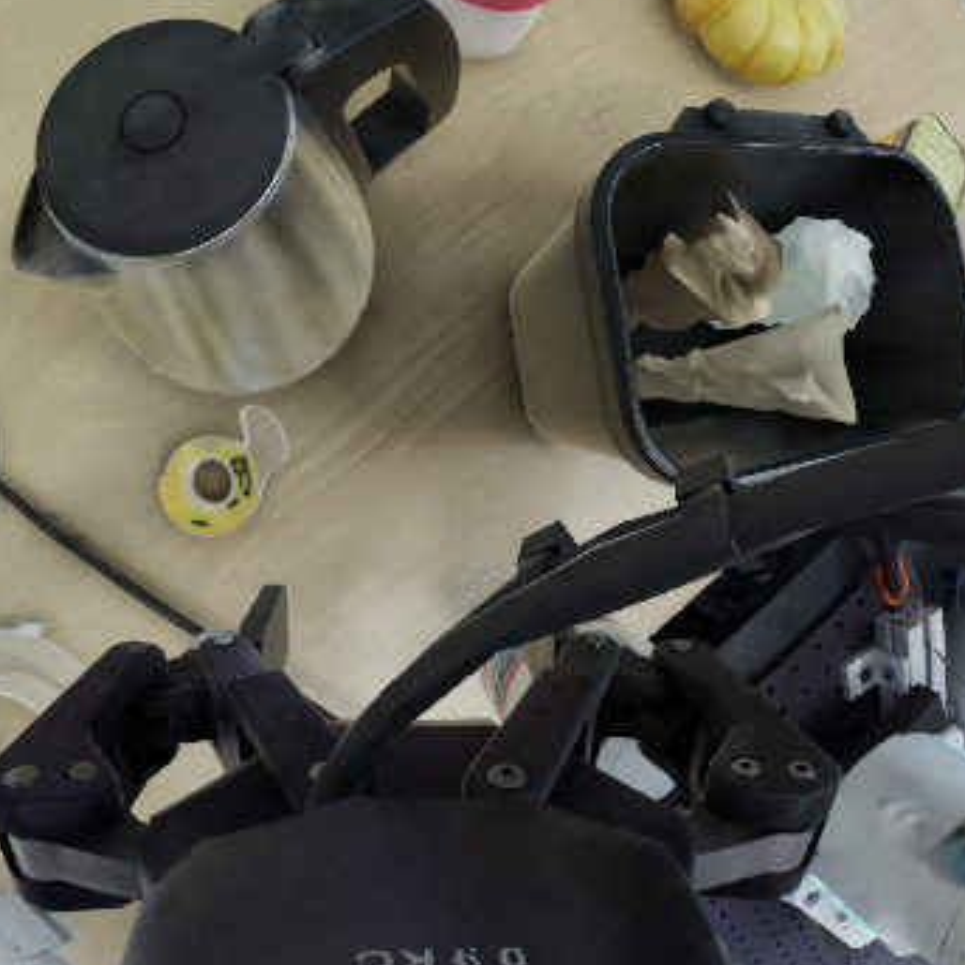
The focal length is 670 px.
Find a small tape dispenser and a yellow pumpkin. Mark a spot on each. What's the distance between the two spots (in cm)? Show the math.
Small tape dispenser: at (181, 490), depth ≈ 33.8 cm
Yellow pumpkin: at (791, 26), depth ≈ 31.6 cm
Offset across the image ≈ 46.4 cm
Depth offset = 33.8 − 31.6 = 2.2 cm
Straight-line distance = √(offset across the image² + depth offset²) = √(46.4² + 2.2²) = 46.5 cm
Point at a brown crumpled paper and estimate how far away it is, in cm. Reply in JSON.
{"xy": [727, 268], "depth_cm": 24.1}
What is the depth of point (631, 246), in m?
0.339
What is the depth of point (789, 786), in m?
0.083
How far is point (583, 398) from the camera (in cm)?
25.6
